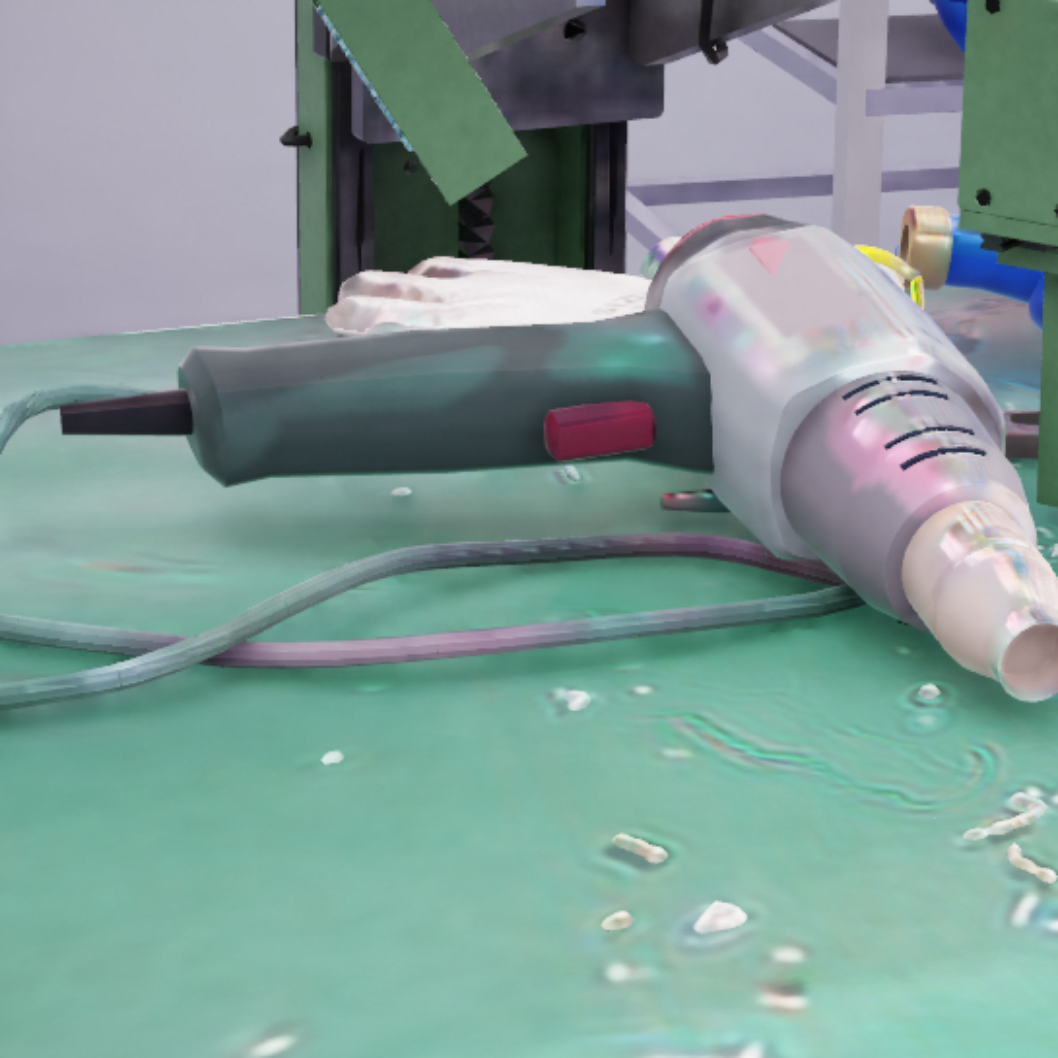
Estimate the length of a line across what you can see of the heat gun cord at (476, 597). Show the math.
True size ~ 21.8 cm
Endpoints: (49, 646), (800, 561)
Size in pixels = sqrt((800 - 49)**2 + (646 - 561)**2) = 756 px
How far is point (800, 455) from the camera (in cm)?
108.6
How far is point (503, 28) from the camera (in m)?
1.478
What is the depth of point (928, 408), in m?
1.074
